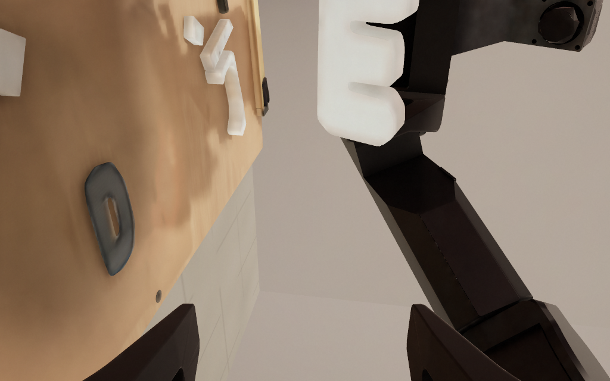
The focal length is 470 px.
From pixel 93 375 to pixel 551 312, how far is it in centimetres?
44.4

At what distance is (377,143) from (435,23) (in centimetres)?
8.9

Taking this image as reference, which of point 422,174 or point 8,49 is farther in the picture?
point 422,174

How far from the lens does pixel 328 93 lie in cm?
18.9

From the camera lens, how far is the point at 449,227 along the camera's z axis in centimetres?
48.8

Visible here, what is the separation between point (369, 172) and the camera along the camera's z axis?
60.2 cm

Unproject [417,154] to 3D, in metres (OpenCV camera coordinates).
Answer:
(0.146, -0.047, 0.607)

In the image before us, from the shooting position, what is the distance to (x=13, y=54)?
0.565 feet

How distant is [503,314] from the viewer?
43.6cm

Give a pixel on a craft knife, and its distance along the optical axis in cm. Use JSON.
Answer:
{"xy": [261, 105], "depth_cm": 55.5}

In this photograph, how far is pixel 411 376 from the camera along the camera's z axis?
0.111m

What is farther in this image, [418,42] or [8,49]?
[418,42]

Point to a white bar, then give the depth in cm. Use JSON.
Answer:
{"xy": [208, 60], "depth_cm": 37.5}

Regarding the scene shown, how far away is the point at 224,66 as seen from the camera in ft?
1.284

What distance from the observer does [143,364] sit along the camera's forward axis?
0.260 feet

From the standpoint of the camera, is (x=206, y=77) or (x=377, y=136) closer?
(x=377, y=136)

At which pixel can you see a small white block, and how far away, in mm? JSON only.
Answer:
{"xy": [195, 37], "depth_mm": 343}

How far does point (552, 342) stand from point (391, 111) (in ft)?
1.061

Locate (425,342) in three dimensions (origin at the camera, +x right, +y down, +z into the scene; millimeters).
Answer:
(25, 32, 98)

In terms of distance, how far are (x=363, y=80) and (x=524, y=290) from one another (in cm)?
36.7
